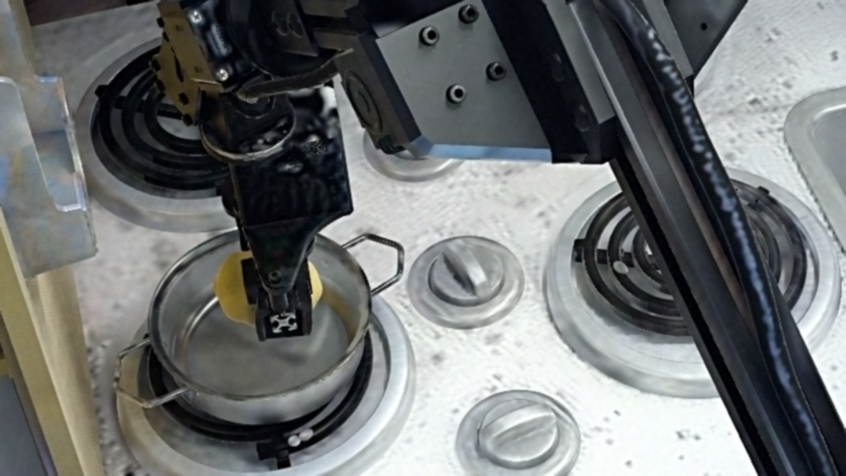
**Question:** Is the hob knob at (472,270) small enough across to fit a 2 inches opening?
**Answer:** yes

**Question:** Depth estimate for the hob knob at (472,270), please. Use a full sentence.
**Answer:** The hob knob at (472,270) is at a depth of 38.8 inches.

